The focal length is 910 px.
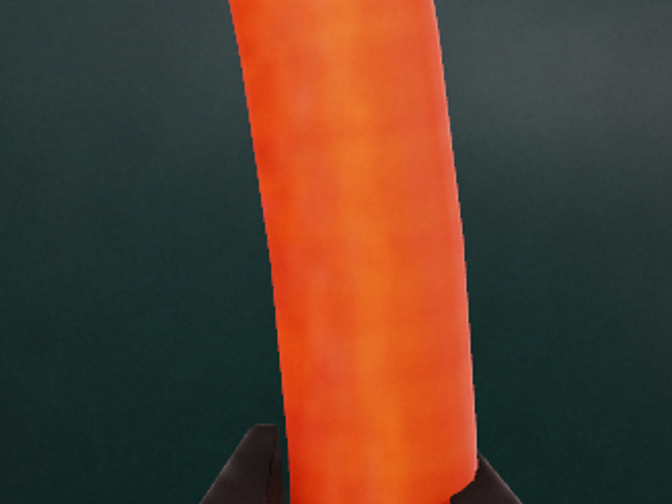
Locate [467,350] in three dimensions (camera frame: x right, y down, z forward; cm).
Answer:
(1.2, 0.9, 8.8)

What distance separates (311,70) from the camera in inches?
3.03

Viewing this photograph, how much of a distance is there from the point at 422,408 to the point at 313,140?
0.026m

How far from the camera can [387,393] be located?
0.082 m

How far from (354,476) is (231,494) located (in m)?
0.013

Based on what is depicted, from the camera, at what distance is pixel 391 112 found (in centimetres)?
7.8

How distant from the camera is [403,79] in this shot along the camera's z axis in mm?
78

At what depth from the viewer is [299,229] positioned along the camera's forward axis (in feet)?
0.266

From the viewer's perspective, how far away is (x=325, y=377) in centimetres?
8.3

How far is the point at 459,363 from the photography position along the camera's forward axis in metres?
0.086

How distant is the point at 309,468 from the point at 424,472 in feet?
0.036

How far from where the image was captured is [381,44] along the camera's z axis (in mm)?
77

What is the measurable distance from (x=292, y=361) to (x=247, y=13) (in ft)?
0.105

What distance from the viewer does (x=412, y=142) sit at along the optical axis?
0.079 m

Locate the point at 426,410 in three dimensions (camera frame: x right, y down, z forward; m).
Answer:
(0.008, 0.014, 0.083)

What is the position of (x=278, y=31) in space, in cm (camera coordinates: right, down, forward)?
(-0.5, -1.9, 7.7)
